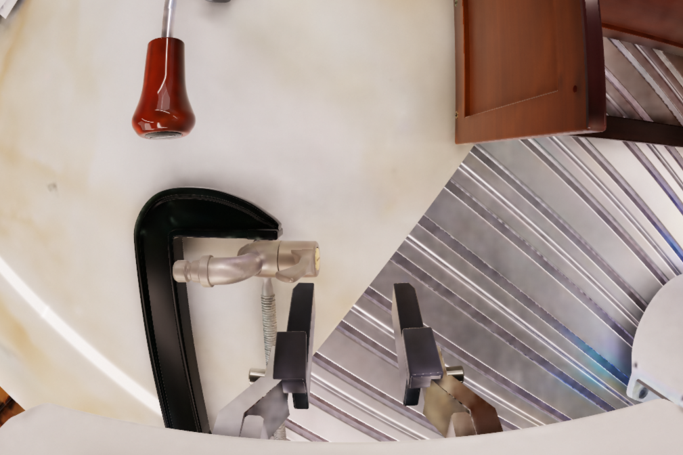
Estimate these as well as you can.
Prompt: Tell me how far the end effector's fingertips are from the spot at (639, 158).
A) 149.5 cm B) 95.0 cm C) 60.4 cm D) 38.4 cm
Response: D

Prompt: which way to nudge the arm for the spot at (603, 303), left or right
A) right B) left
Response: A

Prompt: Move the end effector until it points at the spot at (352, 4) — how far in each direction, sideways and vertical?
A) 0.1 cm to the left, 14.3 cm up B) 0.1 cm to the left, 14.3 cm down
Response: A

Prompt: Tell me whether the jaws would still fall short of the spot at (352, 4) once pushed 30 cm along their axis.
A) No B) Yes
Response: A

Prompt: In the direction the gripper is pointing, how far off is the spot at (603, 303)?
A) 73.0 cm B) 34.7 cm C) 16.5 cm
Response: C

